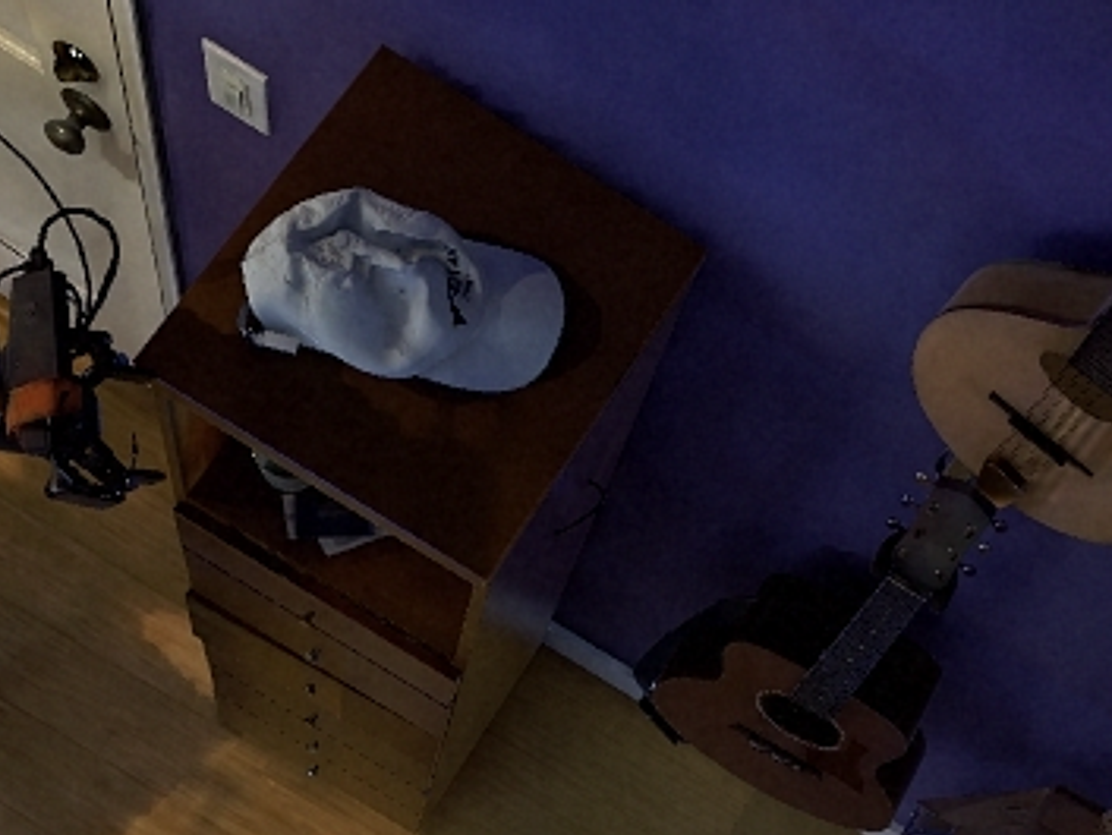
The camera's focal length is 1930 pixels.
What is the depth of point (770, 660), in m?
2.315
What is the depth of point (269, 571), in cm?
209.1
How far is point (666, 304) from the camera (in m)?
1.843
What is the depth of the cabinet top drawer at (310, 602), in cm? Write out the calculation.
Actual size ≈ 36.1 cm
Edges: (173, 519), (456, 691)
Size in the image = √((456 - 173)² + (691 - 519)²) = 331 px
Depth = focal length × actual size / size in the image = 1930 × 36.1 / 331 = 210.5 cm
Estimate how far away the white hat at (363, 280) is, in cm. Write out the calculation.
Actual size ≈ 28.6 cm
Edges: (246, 253), (563, 326)
Size in the image = √((563 - 246)² + (326 - 253)²) = 325 px
Depth = focal length × actual size / size in the image = 1930 × 28.6 / 325 = 169.8 cm
